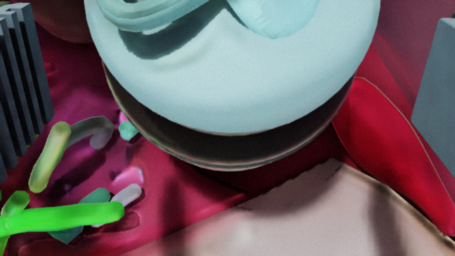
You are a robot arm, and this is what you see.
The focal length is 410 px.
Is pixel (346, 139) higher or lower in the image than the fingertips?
In the image, pixel (346, 139) appears lower than the fingertips.

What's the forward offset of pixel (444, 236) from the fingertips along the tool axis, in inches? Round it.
Pixel (444, 236) is 2 in ahead.

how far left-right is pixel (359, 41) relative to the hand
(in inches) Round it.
1 in right.

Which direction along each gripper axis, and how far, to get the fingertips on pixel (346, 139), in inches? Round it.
2 in right, 2 in down and 3 in forward to get there.

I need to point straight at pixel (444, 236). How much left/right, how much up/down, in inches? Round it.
Correction is 4 in right and 4 in down.

